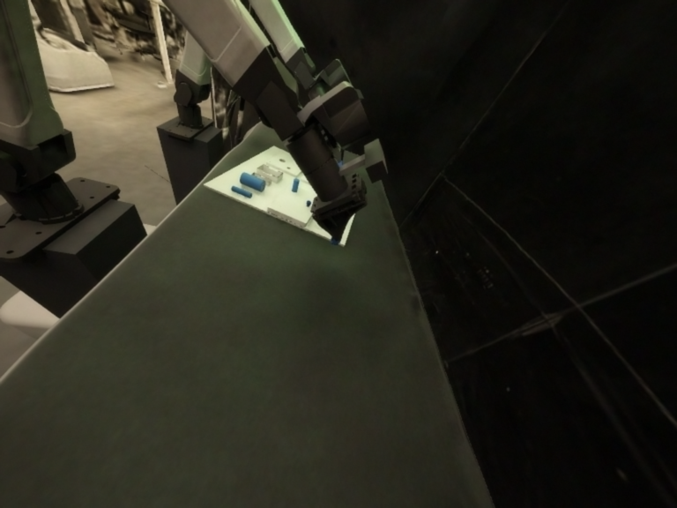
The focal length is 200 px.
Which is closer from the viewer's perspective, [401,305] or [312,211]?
[312,211]

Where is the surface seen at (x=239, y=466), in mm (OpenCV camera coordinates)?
(-110, 236, 225)

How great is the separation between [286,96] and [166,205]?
62.53 inches

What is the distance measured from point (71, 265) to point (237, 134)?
1046 mm

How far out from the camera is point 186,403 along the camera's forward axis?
244 mm

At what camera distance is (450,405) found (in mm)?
345

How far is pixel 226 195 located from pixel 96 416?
1.430 feet

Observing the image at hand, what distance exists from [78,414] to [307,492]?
258 mm

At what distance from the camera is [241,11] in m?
0.194

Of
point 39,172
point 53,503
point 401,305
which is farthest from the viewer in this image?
point 401,305

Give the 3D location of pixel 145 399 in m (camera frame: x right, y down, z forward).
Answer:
(-0.224, 0.169, 0.236)

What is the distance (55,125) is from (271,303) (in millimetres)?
372

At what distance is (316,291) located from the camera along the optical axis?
413 mm

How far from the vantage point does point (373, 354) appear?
1.189ft

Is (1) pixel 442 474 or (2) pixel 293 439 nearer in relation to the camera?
(2) pixel 293 439

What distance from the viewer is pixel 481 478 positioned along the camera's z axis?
28.9 centimetres

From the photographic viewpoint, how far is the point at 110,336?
0.262 metres

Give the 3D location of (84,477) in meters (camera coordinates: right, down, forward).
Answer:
(-0.238, 0.209, 0.189)

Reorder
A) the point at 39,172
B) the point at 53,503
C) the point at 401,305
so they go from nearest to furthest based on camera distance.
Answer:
the point at 53,503 < the point at 39,172 < the point at 401,305

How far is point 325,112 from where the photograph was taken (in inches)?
10.21

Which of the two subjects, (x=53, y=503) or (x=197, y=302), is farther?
(x=197, y=302)

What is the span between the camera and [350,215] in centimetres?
36.5

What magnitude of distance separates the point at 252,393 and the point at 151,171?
6.520 ft
